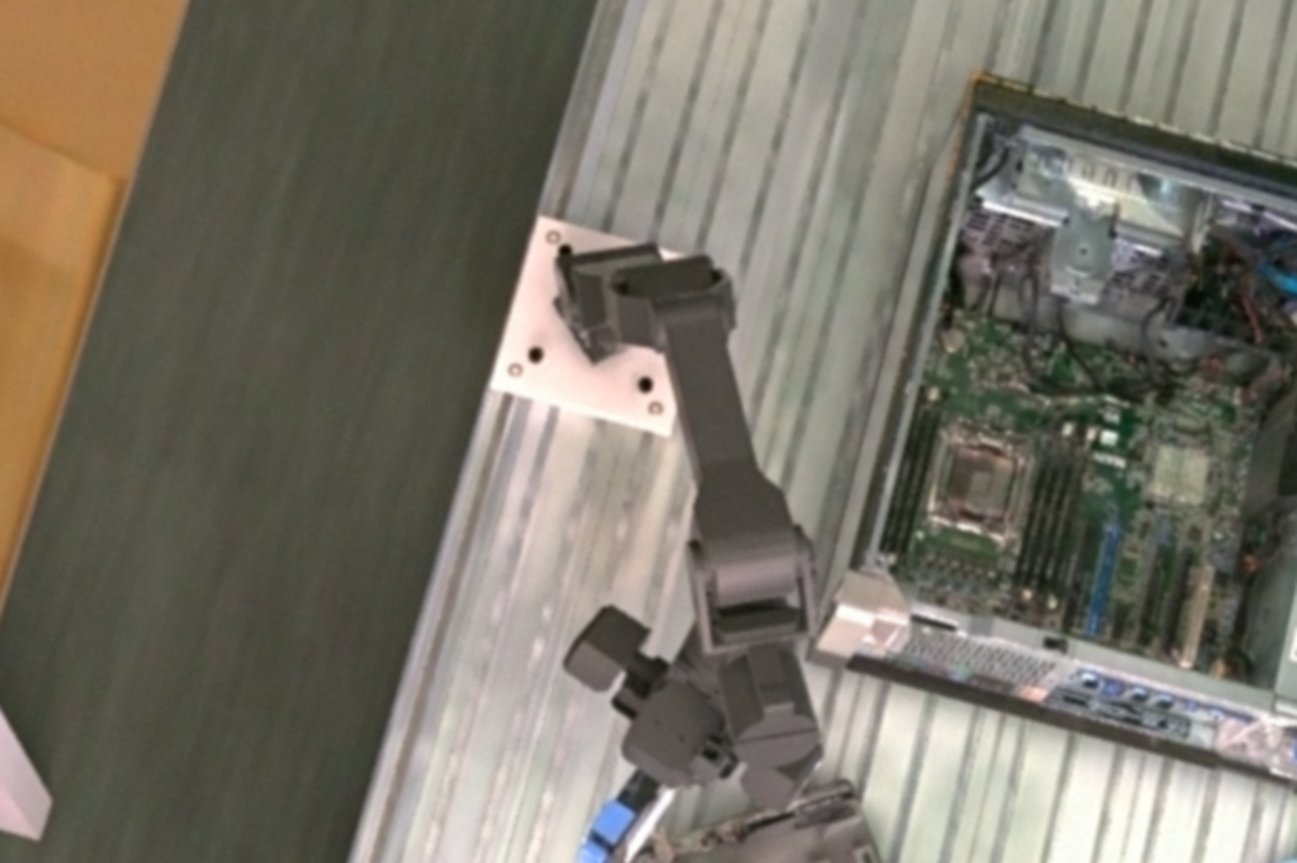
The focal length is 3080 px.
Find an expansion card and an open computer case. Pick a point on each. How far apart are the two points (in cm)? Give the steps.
Expansion card: at (809, 811), depth ≈ 240.1 cm
Open computer case: at (1001, 306), depth ≈ 259.0 cm
Gap in the image plane ≈ 44.4 cm
Depth gap = 259.0 - 240.1 = 18.9 cm
Total distance = √(gap in the image plane² + depth gap²) = √(44.4² + 18.9²) = 48.3 cm
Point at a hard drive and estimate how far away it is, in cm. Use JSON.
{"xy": [634, 803], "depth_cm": 217.3}
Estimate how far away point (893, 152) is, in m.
2.63
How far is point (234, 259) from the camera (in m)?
3.44
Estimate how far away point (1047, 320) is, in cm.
259.0
